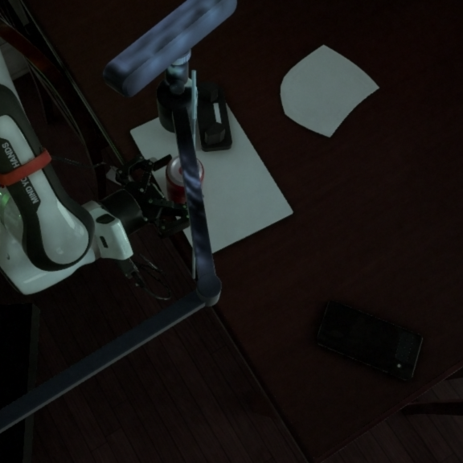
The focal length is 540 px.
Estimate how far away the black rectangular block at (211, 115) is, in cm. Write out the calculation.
Real span ≈ 13.5 cm
Endpoints: (207, 82), (217, 150)
Span in pixels = √((217 − 207)² + (150 − 82)²) = 69 px
Depth = focal length × real span ÷ span in pixels = 540 × 13.5 ÷ 69 = 105.7 cm
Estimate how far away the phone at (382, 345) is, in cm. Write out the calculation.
Real span ≈ 16.5 cm
Endpoints: (322, 321), (417, 359)
Span in pixels = √((417 − 322)² + (359 − 321)²) = 102 px
Depth = focal length × real span ÷ span in pixels = 540 × 16.5 ÷ 102 = 87.4 cm
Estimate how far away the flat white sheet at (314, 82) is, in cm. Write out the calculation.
Real span ≈ 15.0 cm
Endpoints: (296, 64), (347, 115)
Span in pixels = √((347 − 296)² + (115 − 64)²) = 72 px
Depth = focal length × real span ÷ span in pixels = 540 × 15.0 ÷ 72 = 112.5 cm
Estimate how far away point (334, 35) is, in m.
1.134
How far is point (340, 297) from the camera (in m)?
0.964
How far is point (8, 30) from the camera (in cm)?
95.6
